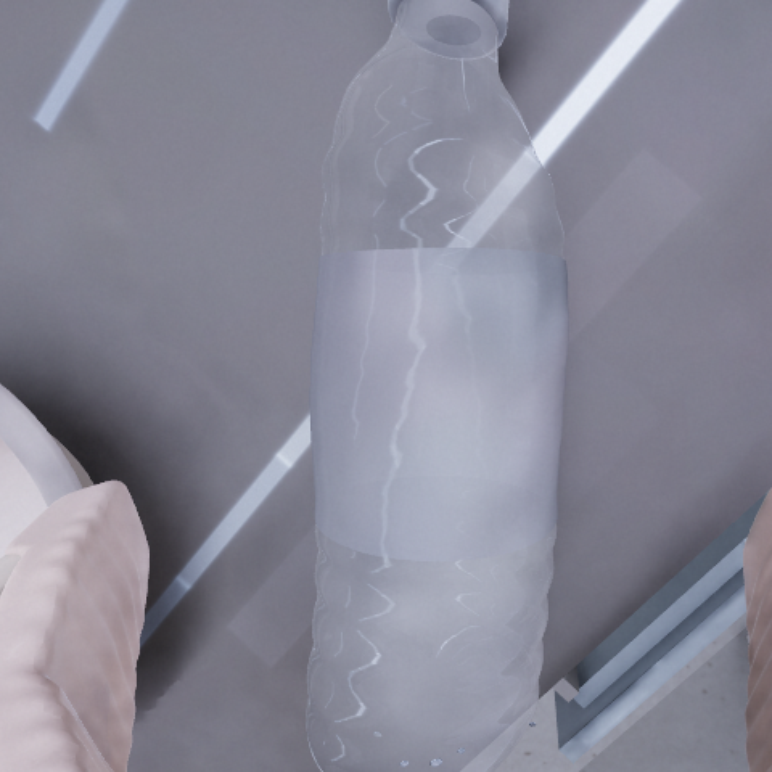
Input: Compared with the jaws, is the spot at pixel (118,158) on the left or the right? Reply in plain English.
Output: I'd say left.
Input: Tell me whether the spot at pixel (106,301) is left or right of the end effector. Reply in plain English.
Output: Pretty sure it's left.
Input: By how much should the gripper move forward to bring its tips level with the spot at pixel (118,158)? Reply in plain English.
Output: About 111 millimetres.
Input: Say the depth of the spot at pixel (106,301). Reply in plain English.
Output: About 200 millimetres.
